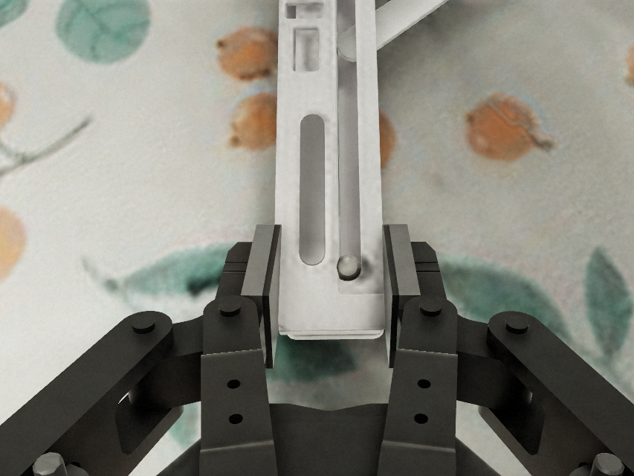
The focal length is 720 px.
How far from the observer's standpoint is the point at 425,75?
24.5 cm

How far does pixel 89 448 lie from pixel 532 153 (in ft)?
0.536

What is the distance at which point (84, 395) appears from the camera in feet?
0.457

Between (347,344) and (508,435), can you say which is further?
(347,344)

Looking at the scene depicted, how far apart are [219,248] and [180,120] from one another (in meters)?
0.047

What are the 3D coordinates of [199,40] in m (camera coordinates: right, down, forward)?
(-0.041, -0.068, 0.252)

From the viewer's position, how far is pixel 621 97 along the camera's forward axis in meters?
0.240

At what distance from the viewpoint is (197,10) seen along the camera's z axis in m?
0.256

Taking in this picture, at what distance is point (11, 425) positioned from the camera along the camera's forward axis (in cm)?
13.3

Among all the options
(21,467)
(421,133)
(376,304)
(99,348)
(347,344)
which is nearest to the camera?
(21,467)

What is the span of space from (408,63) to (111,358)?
14.9 cm

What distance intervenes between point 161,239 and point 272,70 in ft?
0.227

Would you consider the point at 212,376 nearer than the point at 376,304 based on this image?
Yes

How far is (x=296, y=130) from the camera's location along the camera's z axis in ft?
0.693

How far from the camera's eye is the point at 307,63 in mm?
221

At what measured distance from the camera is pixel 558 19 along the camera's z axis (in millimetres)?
251

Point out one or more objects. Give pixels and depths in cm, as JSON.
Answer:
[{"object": "white stand", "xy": [343, 259], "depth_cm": 19.7}]

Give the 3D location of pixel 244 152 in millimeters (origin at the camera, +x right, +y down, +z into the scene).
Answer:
(-24, -28, 238)
